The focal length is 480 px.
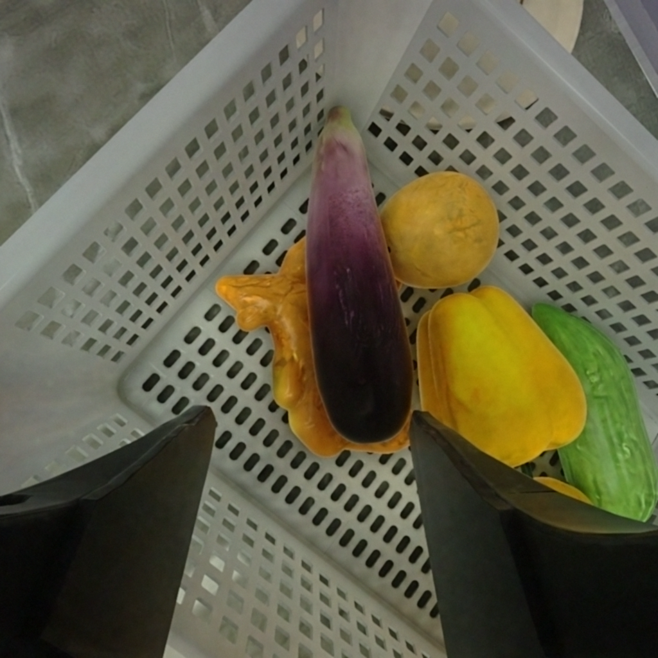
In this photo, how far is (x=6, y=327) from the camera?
0.155 meters

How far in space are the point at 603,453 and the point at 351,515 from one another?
0.447 ft

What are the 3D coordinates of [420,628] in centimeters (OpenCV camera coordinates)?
(5.0, 16.5, 26.5)

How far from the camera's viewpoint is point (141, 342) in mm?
239

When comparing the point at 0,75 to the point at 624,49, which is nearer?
the point at 0,75

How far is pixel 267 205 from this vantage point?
0.849 feet

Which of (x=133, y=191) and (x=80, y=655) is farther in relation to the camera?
(x=133, y=191)

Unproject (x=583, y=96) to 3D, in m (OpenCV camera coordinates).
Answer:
(0.102, -0.093, 0.193)

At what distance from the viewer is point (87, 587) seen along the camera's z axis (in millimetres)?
75

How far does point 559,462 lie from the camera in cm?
29.0

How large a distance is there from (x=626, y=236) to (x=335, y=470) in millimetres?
246

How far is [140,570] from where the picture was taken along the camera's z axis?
96mm

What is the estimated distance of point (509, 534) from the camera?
0.074 m

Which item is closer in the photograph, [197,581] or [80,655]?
[80,655]

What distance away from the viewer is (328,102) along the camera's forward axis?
0.790 feet

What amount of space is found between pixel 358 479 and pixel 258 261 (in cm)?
13.1

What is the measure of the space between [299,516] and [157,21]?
283 millimetres
